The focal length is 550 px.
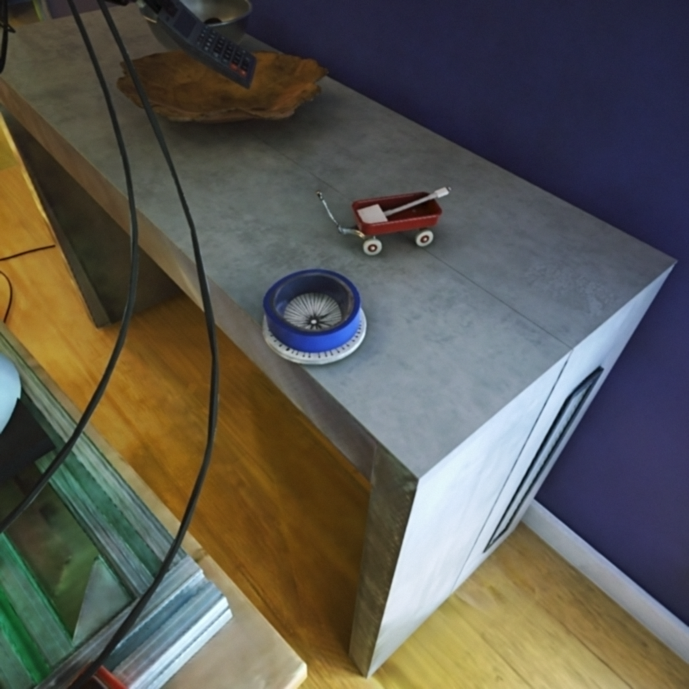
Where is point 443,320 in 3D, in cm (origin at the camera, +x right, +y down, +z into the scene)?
(10.3, -2.5, 57.3)

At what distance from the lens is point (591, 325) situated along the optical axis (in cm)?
57.5

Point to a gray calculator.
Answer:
(233, 68)

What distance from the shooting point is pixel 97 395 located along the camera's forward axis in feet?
1.070

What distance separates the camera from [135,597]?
12.92 inches

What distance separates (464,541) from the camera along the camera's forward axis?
0.830 meters

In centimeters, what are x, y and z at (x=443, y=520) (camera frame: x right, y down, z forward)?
(11.1, 19.9, 62.1)

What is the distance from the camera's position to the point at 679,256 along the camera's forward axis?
27.36 inches

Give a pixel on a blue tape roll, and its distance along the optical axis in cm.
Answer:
[304, 280], 56.9 cm

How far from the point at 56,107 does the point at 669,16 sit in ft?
2.761

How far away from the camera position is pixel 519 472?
2.615 ft

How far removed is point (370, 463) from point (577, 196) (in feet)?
1.633

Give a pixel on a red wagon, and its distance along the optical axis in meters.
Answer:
(395,222), 0.616 meters

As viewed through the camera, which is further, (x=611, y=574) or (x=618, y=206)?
(x=611, y=574)

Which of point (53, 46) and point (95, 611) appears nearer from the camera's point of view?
point (95, 611)

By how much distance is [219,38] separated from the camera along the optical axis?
2.653 ft

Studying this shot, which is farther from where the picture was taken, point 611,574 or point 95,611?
point 611,574

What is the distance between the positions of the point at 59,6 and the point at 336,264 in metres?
1.767

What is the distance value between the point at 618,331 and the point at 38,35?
3.792ft

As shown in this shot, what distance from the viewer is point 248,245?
0.646 meters

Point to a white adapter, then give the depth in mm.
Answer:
[371,212], 635 mm
